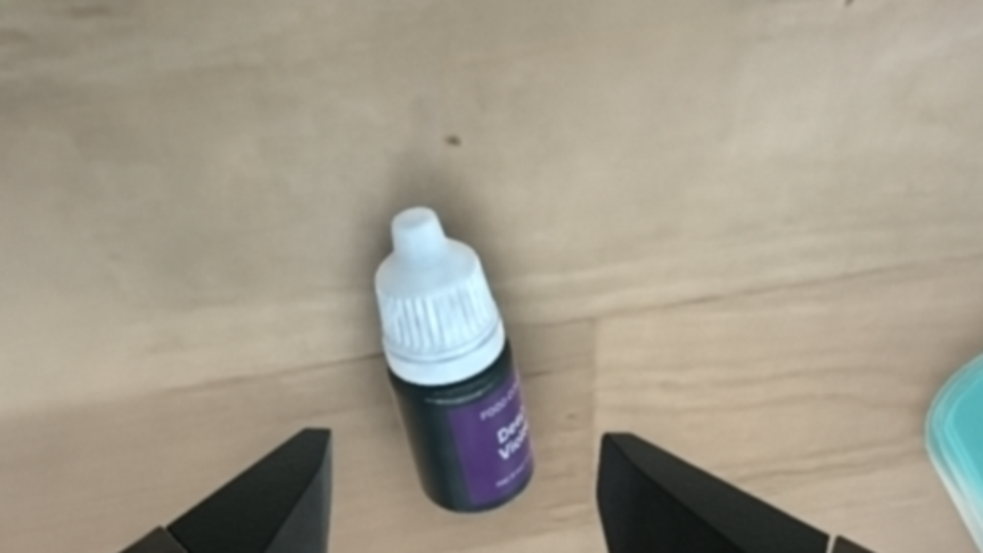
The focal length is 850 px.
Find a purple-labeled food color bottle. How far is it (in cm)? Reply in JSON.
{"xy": [461, 424], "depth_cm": 11.8}
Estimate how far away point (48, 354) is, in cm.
12.4
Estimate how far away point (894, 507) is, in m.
0.171
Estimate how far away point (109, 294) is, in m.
0.120
